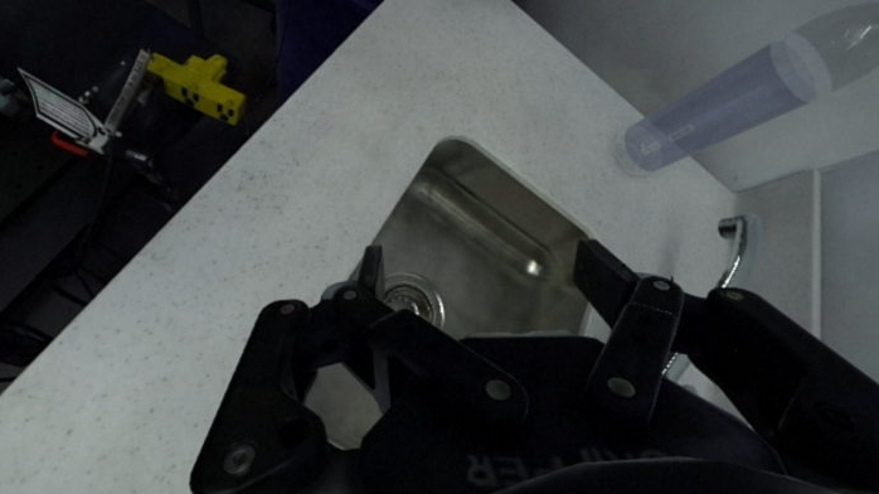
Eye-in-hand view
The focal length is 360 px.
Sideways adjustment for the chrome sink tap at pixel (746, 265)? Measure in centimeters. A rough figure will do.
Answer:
28 centimeters to the right
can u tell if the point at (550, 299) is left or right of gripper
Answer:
right
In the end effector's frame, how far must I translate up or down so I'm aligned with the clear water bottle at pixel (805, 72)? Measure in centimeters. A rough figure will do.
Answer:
7 centimeters up
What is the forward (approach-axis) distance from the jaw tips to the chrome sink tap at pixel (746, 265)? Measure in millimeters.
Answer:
134 millimeters
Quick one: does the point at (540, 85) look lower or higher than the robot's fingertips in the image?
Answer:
higher
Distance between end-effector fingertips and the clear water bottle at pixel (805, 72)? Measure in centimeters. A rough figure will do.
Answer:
40 centimeters
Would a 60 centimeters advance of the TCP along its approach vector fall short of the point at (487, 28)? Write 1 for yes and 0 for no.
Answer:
0
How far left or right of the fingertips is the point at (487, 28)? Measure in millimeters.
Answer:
80 millimeters to the right
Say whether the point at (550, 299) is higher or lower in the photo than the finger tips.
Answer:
lower
